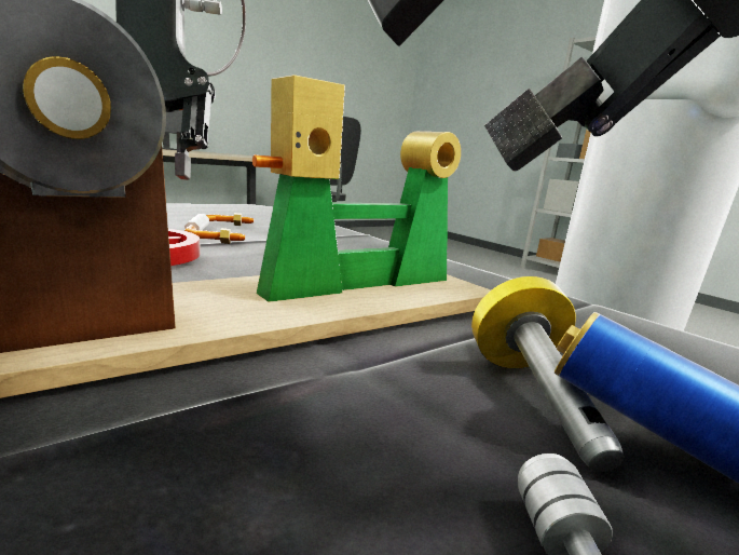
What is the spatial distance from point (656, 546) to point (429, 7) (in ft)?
0.494

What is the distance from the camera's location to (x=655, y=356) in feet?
0.492

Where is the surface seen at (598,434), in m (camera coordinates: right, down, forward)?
(0.079, 0.055, 0.149)

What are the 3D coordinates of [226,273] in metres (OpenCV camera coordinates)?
(-0.113, 0.000, 0.356)

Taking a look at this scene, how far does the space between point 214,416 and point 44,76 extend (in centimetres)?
11.8

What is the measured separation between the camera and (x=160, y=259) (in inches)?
7.82

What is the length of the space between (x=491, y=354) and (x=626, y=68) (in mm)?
130

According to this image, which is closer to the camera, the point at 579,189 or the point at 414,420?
the point at 414,420

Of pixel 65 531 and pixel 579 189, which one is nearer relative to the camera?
pixel 65 531

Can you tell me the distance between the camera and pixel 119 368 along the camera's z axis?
179 millimetres

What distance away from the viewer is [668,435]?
0.146m

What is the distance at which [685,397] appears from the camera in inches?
5.56

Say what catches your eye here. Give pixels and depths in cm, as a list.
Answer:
- pipe [227,234]: 45.4 cm
- yellow disc [520,326]: 21.1 cm
- boiler [91,80]: 14.3 cm
- piston [564,517]: 10.6 cm

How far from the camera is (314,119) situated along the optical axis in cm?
24.3

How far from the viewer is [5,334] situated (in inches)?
6.73

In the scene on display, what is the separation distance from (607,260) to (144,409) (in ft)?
1.798

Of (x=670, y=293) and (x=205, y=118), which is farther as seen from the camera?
(x=670, y=293)

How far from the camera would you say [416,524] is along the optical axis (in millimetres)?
120
